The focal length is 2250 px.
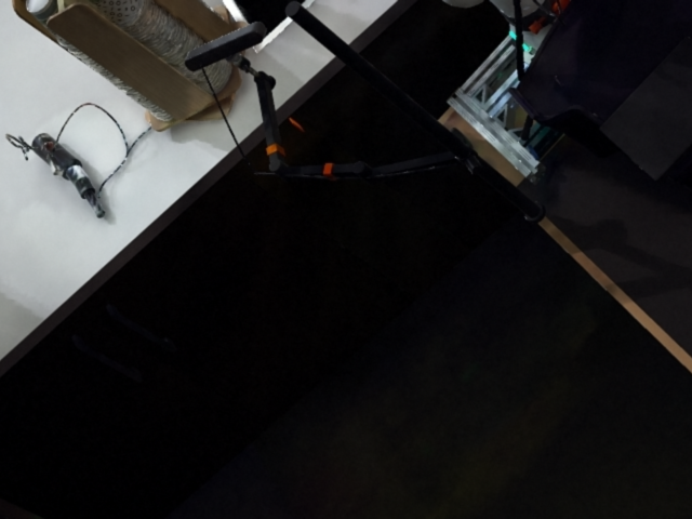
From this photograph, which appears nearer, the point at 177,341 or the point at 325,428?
the point at 177,341

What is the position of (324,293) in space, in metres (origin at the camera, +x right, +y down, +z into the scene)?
(-0.046, 0.075, 4.944)

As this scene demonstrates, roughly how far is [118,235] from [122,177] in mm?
132

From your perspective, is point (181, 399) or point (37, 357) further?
point (181, 399)

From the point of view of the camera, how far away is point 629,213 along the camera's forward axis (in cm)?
403.9

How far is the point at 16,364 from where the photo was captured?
4670 mm

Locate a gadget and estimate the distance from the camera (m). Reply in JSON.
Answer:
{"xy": [52, 155], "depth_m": 4.688}

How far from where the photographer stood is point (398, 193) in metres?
4.83

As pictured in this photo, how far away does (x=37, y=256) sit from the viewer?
15.372ft

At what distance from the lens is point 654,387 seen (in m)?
4.77

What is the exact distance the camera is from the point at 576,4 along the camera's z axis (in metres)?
4.05

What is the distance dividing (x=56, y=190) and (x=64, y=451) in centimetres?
60.0

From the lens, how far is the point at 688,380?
473.7cm

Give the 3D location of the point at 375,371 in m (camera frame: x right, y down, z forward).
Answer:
(0.069, 0.259, 5.194)

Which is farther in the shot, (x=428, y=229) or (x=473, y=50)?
(x=428, y=229)

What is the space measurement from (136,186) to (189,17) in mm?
389

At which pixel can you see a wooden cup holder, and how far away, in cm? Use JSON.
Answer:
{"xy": [110, 45], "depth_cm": 433.1}

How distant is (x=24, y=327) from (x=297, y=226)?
61.2 centimetres

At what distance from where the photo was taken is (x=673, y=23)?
3.91m
